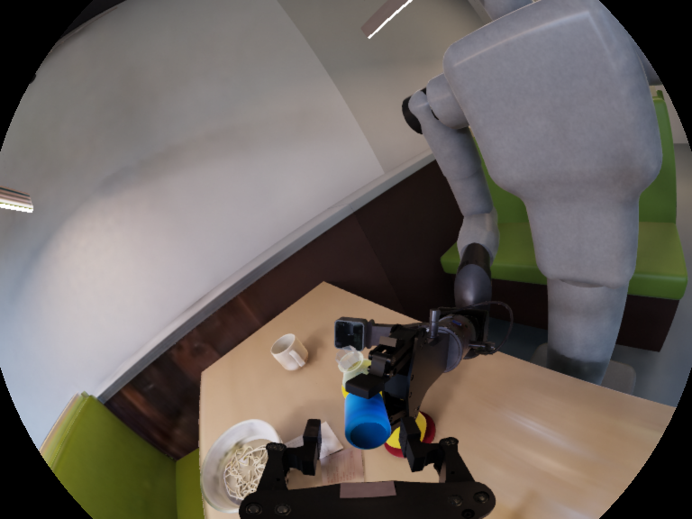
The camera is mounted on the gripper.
To be in line with the surface at 473,88, the fingertips should slide 14.3 centimetres right.
The left-right offset of the surface at 358,391 with respect to the end effector is 0.1 centimetres left.
In the gripper's frame, the surface at 473,88 sits relative to its pointing line, up or down, at 30.3 centimetres up.
In its own frame, the gripper should go toward the surface at 523,71 by 17.6 centimetres right and 29.4 centimetres up.
For the jaws to point directly at the surface at 358,391, the camera frame direction is up.
Along the gripper's pointing direction, the surface at 473,88 lies ahead of the fingertips by 9.7 centimetres.
For the fingertips to be even with the surface at 358,391, the arm must advance 2.0 centimetres.
The approach depth from the fingertips to the surface at 523,71 is about 3.5 centimetres.
